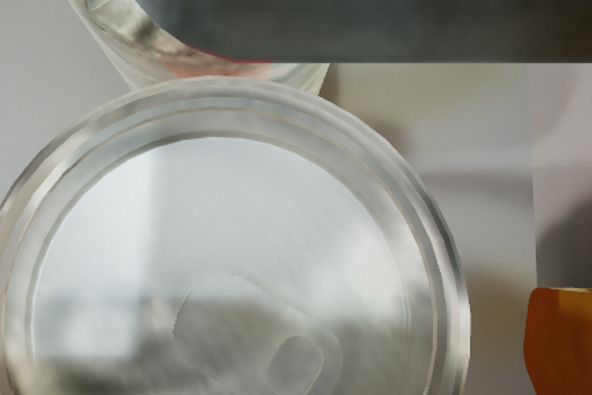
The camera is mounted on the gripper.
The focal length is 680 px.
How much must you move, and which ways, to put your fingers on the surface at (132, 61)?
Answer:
Move the gripper 2.5 centimeters to the left, 4.2 centimeters up and 1.7 centimeters forward.
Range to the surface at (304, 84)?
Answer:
15.2 centimeters, roughly.
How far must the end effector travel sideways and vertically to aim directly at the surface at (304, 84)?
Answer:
I'd say 0.9 centimeters to the right and 3.4 centimeters up.
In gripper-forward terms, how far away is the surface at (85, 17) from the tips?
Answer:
1.5 centimeters along the approach axis.
